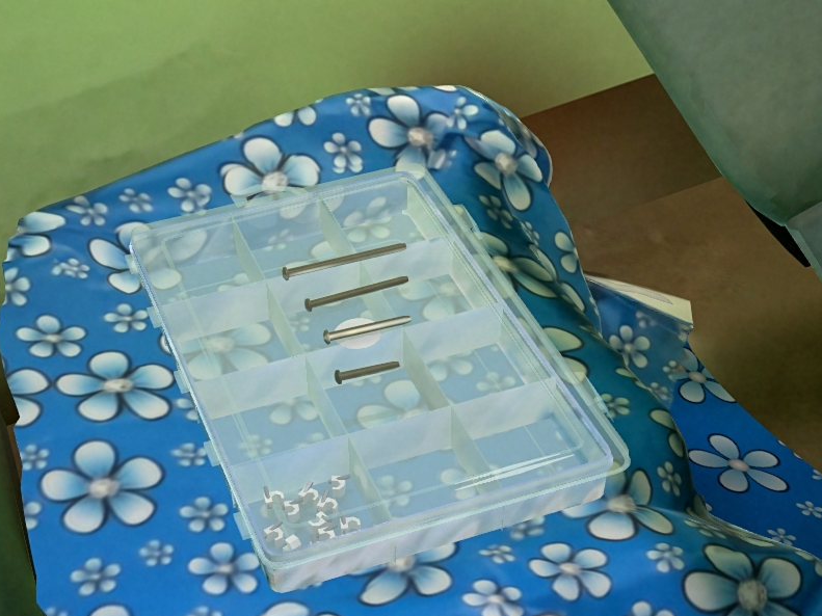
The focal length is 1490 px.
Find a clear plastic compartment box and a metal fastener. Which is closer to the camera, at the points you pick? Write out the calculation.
Clear plastic compartment box: pixel (380, 492), depth ≈ 72.9 cm
Metal fastener: pixel (325, 263), depth ≈ 86.2 cm
Compare the depths: 72.9 < 86.2
Closer: clear plastic compartment box
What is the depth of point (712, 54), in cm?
48.4
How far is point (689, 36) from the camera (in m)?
0.49
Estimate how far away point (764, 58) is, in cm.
47.2
